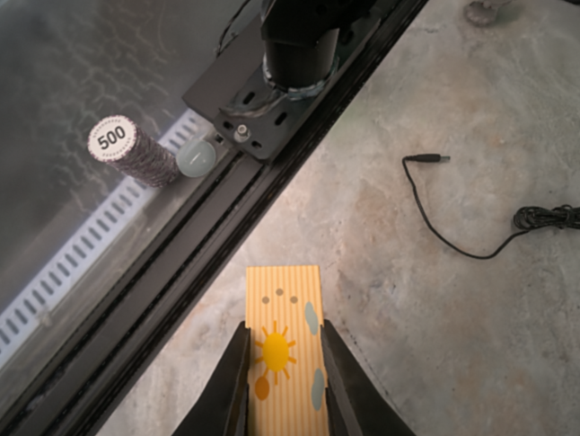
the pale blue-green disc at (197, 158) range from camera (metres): 0.225
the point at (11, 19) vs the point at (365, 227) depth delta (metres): 0.042
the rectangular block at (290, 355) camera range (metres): 0.087
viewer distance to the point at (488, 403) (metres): 0.210
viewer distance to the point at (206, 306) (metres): 0.219
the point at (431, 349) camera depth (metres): 0.215
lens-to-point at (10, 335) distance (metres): 0.210
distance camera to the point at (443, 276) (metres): 0.225
